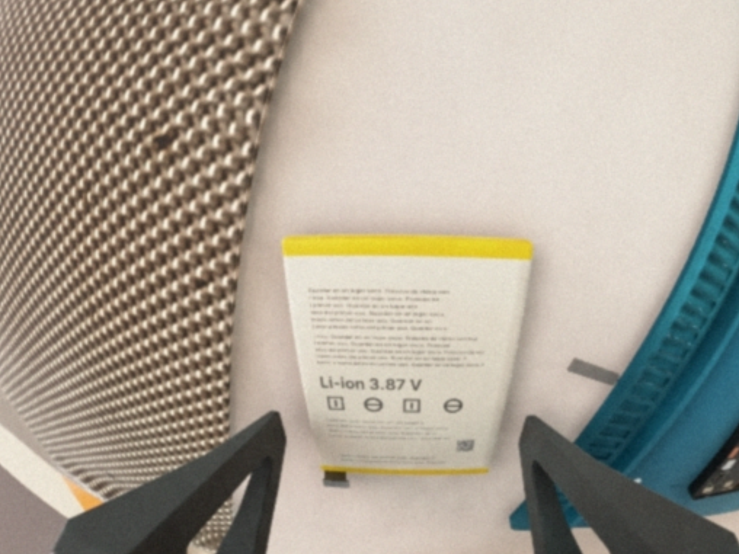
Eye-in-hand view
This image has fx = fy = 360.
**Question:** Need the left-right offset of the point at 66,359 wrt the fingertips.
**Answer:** left: 0.154 m

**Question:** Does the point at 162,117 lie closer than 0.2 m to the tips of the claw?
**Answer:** yes

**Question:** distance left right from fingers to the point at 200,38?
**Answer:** left: 0.052 m

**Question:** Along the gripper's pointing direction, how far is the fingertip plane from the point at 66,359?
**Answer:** 0.006 m

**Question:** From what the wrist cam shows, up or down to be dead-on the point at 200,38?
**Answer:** up

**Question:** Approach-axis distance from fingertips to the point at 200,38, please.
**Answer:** 0.006 m

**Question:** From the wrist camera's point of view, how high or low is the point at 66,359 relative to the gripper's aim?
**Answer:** up: 0.015 m

